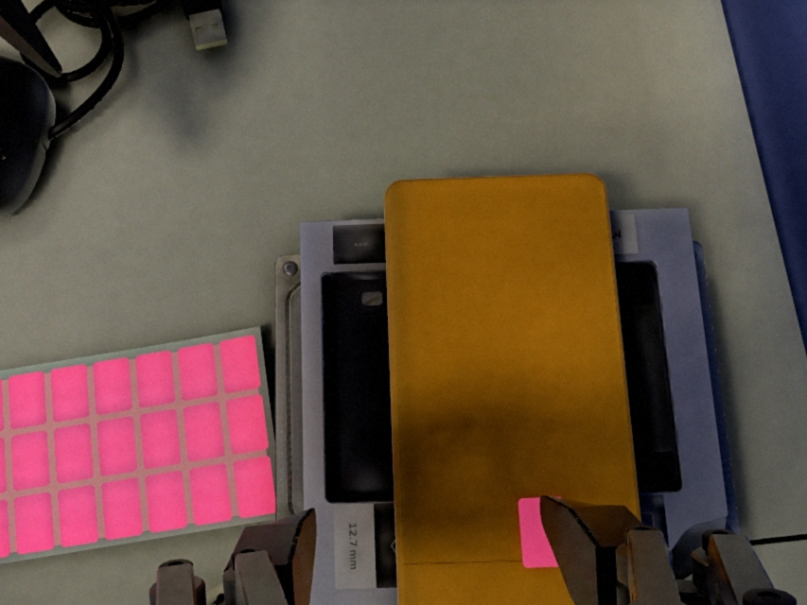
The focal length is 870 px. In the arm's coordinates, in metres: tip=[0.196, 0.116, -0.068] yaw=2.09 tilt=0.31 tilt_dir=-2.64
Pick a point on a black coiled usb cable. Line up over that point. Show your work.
Black coiled usb cable: pixel (114, 23)
Where the gripper would land: (424, 514)
Error right in the picture ≈ -0.103 m
Error up in the picture ≈ 0.190 m
Picture right, in the arm's axes = (cos(yaw), sin(yaw)) = (cos(2.09), sin(2.09)) = (-0.496, 0.868)
Picture up, in the arm's axes = (-sin(yaw), cos(yaw)) = (-0.868, -0.496)
Move = error right × picture right + error up × picture up = -0.103 × (-0.496, 0.868) + 0.190 × (-0.868, -0.496) = (-0.114, -0.184) m
Target = tip + move = (0.196, 0.116) + (-0.114, -0.184) = (0.082, -0.068) m
Distance to move = √((-0.114)² + (-0.184)²) = 0.216 m
Lined up already (within 0.02 m)? 0.216 ≥ 0.02, so no
